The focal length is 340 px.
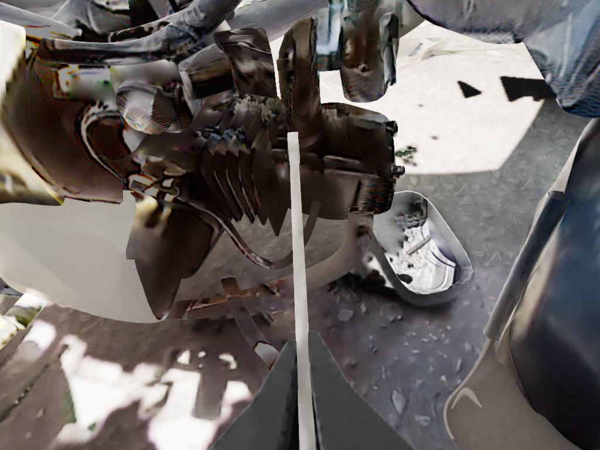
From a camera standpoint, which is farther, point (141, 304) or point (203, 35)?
point (141, 304)

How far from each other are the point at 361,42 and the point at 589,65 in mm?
127

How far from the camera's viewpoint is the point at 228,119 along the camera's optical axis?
0.306 m

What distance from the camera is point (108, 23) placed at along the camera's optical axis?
0.727 feet

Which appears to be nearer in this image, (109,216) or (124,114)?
(124,114)

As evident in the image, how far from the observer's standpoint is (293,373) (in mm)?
86

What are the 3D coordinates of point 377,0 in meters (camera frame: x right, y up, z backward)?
(0.044, 0.128, -0.194)

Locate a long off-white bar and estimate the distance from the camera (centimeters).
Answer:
(297, 215), 13.5 centimeters

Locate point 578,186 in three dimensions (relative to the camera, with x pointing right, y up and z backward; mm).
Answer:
(142, 20, -173)

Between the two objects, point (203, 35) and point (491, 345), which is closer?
point (203, 35)

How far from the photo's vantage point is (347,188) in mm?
272

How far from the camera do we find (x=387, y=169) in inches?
10.31

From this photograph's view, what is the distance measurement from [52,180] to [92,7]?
0.119 m

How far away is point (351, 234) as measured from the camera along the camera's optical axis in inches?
12.12

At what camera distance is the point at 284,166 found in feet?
0.894

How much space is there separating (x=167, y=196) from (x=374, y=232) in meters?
0.456

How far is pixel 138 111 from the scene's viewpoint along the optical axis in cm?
21.4

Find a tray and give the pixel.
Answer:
[420,238]

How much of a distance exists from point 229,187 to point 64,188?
0.395 feet
